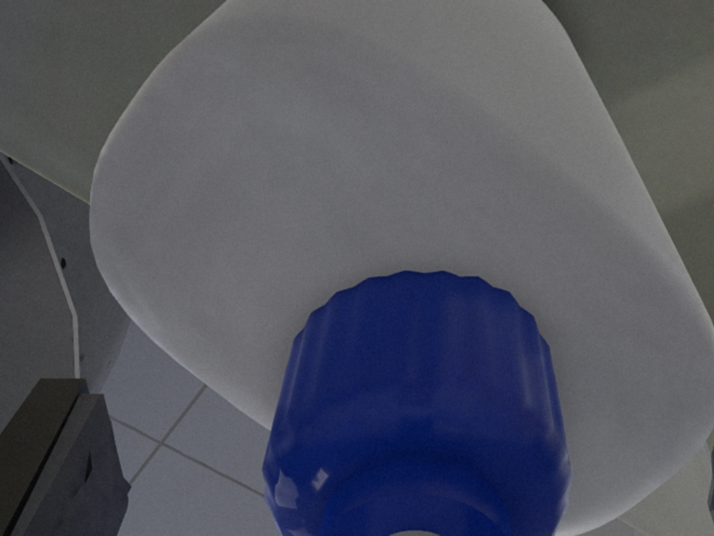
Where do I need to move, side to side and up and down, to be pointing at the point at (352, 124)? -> left 0.7 centimetres and up 2.6 centimetres
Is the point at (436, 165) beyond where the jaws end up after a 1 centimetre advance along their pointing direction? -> yes
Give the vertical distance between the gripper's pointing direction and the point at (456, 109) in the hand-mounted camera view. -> up 2.5 centimetres
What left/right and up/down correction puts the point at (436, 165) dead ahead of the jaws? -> right 0.2 centimetres and up 2.1 centimetres
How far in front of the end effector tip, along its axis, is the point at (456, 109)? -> 2.9 centimetres
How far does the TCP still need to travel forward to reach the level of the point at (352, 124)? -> 2.2 centimetres
